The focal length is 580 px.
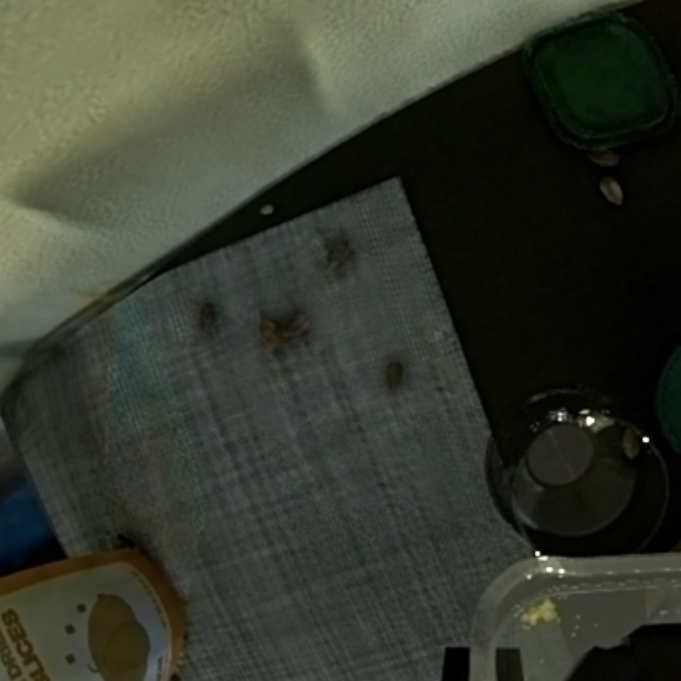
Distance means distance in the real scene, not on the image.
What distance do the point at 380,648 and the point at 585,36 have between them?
425mm

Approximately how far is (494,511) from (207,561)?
0.197 meters

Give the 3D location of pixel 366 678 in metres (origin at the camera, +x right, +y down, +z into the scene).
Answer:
(0.008, 0.225, 0.347)

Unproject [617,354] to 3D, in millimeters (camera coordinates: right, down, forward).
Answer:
(163, 6, 317)

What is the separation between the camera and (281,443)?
36.3cm

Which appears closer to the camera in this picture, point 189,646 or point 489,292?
point 489,292

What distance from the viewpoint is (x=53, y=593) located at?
302mm

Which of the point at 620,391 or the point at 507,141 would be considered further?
the point at 507,141

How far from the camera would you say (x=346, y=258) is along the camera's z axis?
0.356 m

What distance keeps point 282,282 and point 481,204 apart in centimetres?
13.0

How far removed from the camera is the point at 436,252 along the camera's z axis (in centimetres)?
34.5

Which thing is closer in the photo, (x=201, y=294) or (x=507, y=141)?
(x=507, y=141)

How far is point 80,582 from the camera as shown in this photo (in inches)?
12.75

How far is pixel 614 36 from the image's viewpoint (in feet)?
1.050

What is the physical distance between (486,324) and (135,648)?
12.05 inches

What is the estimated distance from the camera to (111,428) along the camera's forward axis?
393mm

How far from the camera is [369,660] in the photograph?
346 mm
